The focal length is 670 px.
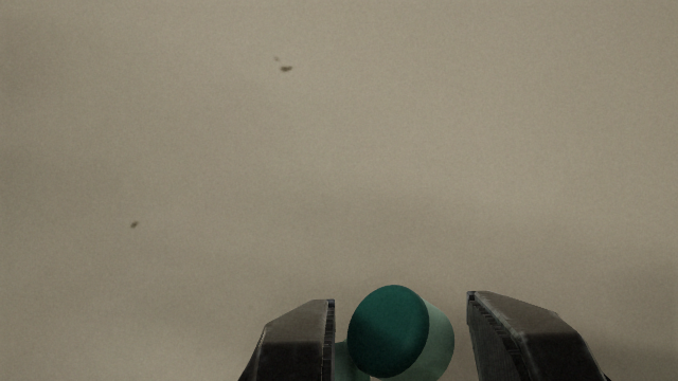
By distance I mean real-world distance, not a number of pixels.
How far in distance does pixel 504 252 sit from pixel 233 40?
0.092m

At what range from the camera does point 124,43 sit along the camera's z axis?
0.610 feet

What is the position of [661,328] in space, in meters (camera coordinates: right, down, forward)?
(0.069, 0.030, 0.143)

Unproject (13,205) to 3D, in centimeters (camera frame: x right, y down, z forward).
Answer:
(-8.2, 0.4, 16.8)

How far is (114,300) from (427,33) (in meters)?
0.104

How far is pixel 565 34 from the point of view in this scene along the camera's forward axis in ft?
0.576

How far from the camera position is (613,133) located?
0.163 metres

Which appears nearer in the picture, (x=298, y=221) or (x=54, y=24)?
(x=298, y=221)

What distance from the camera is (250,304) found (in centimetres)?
15.3

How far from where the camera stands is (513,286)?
0.149m

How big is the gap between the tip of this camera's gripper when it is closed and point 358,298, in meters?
0.046

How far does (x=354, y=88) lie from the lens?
0.571 feet

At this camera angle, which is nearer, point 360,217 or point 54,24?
point 360,217

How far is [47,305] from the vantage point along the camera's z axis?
157 millimetres

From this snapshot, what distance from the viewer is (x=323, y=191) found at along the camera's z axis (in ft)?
0.534

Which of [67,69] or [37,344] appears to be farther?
[67,69]

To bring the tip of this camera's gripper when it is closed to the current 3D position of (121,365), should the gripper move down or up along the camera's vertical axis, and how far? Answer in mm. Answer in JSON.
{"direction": "down", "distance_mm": 20}

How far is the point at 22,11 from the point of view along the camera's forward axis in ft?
0.636

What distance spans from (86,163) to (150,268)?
0.035m

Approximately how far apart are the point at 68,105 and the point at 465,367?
12.2 cm

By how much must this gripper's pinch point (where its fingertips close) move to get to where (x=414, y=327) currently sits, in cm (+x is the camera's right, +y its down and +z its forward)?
(0.2, 0.1, -1.1)

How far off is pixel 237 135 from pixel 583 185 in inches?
3.37

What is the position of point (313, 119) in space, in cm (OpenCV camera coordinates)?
(-0.7, -1.8, 17.1)

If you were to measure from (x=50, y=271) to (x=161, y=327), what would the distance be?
0.105 feet

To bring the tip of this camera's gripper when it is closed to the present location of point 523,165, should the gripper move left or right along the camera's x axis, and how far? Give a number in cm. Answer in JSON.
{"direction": "right", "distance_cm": 3.6}
